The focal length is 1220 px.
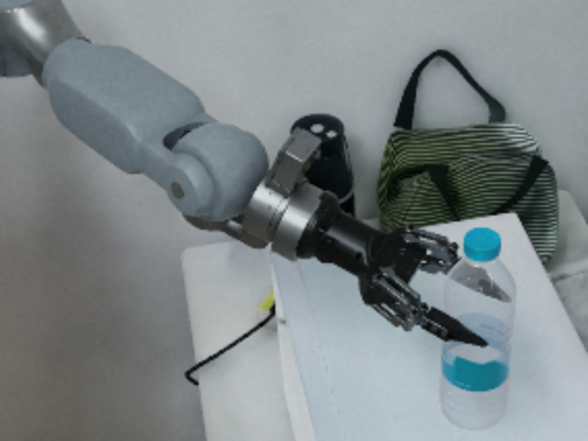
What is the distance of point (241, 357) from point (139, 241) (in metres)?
0.293

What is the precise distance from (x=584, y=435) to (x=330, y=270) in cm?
35.9

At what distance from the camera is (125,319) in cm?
199.9

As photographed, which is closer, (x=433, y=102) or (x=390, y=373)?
(x=390, y=373)

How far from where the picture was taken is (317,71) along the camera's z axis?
1765 millimetres

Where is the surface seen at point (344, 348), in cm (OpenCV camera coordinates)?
(5.5, 14.2, 135.7)

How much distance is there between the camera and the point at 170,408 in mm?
2144

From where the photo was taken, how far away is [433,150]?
5.909 feet

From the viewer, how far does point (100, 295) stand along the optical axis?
6.424ft

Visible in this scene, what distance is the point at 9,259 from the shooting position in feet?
6.184

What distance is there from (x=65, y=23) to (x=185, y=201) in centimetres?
29.1

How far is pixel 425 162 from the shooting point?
1793 millimetres

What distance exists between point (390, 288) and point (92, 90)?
0.369 meters

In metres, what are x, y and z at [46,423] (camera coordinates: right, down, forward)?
(-0.438, 0.361, 2.122)

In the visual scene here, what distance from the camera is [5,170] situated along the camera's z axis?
5.845 feet
